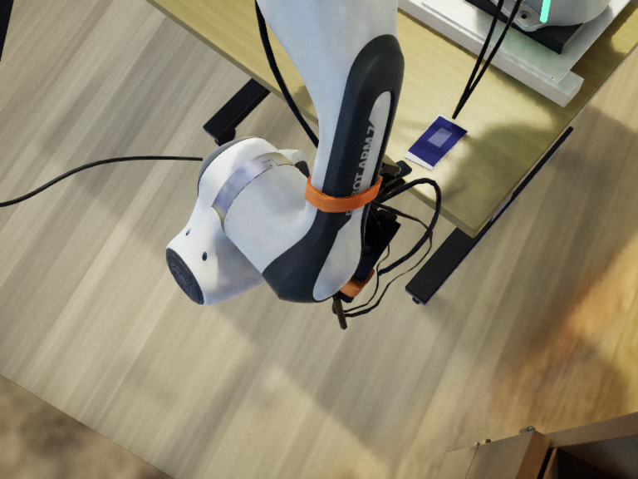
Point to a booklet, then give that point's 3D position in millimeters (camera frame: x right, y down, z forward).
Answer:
(436, 132), at (177, -161, 913)

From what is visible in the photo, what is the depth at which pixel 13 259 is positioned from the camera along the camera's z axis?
1.895 metres

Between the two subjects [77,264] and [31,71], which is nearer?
[77,264]

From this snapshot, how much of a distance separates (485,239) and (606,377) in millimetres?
472

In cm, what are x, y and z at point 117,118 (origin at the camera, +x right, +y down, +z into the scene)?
(-67.6, -40.6, 203.3)

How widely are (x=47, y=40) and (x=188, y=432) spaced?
1.496m

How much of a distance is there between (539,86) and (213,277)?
0.594m

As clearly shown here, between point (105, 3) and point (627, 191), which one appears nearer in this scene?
point (627, 191)

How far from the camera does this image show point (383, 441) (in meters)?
1.572

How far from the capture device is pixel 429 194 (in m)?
0.884

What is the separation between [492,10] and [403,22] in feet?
0.477

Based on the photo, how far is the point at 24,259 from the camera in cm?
189.1

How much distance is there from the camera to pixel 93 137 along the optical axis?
2.019 metres

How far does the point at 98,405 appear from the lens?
1.700 meters

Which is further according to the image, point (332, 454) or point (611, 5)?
point (332, 454)

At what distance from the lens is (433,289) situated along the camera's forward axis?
1.582 meters

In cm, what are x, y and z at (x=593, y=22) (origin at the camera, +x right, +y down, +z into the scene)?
(41.0, -32.3, 90.4)

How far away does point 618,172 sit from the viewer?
174.8cm
